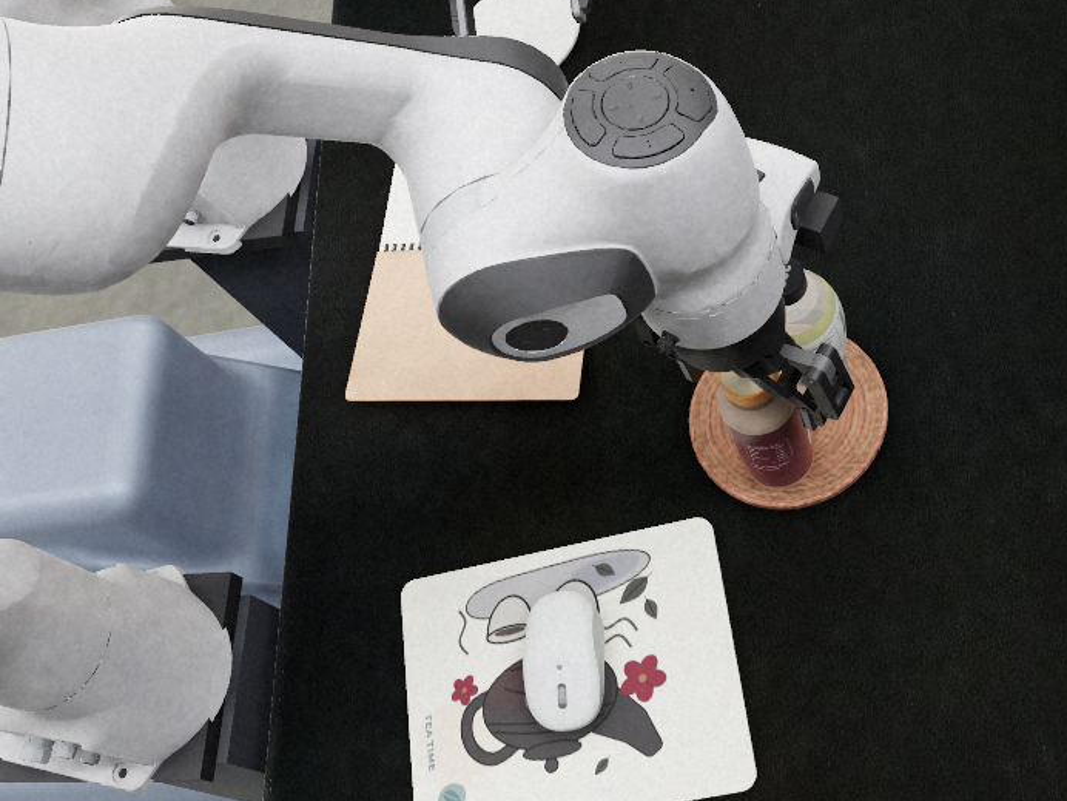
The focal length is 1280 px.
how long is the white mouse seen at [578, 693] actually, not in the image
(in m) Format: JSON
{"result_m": 0.104}
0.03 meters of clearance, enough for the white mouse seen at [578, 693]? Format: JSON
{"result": false}
